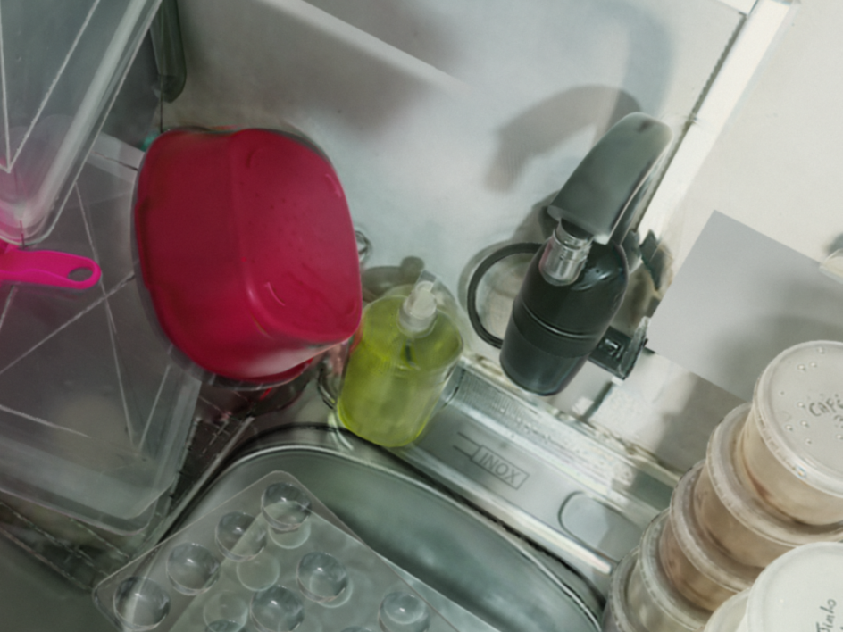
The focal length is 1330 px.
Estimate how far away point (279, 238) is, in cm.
106.4
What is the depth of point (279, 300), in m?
1.033
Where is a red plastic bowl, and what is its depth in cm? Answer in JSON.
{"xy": [250, 278], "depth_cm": 102.1}
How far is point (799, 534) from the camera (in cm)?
93.9
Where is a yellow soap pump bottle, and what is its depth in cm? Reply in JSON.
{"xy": [411, 378], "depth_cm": 119.2}
